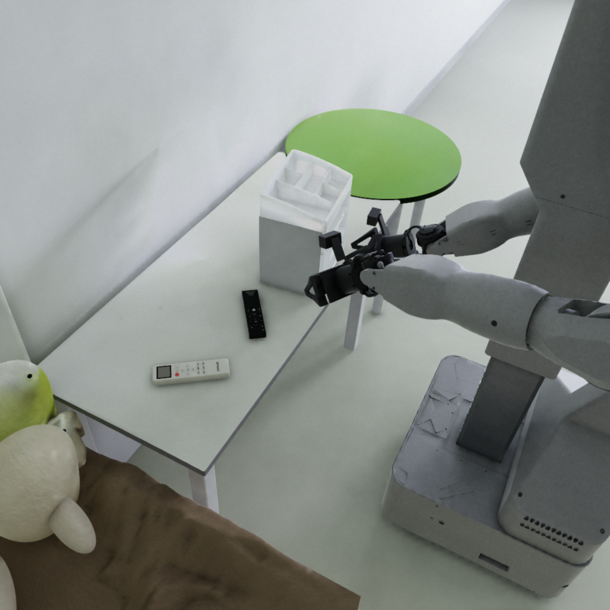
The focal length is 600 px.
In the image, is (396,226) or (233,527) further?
(396,226)

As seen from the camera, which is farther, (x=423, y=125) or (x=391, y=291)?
(x=423, y=125)

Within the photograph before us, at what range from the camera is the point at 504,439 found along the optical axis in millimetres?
1497

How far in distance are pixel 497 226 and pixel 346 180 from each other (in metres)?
0.395

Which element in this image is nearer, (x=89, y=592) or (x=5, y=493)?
(x=5, y=493)

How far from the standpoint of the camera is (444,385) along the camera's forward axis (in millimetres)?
1736

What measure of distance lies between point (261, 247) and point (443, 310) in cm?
57.9

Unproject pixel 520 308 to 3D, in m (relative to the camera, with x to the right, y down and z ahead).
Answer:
(0.327, 0.005, 0.905)

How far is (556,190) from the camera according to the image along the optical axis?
1.013 metres

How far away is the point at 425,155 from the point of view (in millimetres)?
2035

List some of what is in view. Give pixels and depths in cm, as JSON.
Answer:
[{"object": "beige plush toy", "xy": [35, 467], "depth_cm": 103.7}, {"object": "black remote", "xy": [255, 318], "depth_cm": 141.7}, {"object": "white remote", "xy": [183, 372], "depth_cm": 128.6}]

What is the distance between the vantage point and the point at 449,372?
69.80 inches

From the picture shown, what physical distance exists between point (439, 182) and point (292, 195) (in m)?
0.682

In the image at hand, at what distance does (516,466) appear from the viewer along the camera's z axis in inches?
57.61

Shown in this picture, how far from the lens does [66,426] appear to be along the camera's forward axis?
1195 millimetres

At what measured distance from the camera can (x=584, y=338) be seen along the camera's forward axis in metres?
0.828

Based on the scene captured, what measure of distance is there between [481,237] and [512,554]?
2.536 ft

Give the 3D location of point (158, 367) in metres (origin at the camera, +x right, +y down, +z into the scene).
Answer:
(-0.316, 0.135, 1.293)
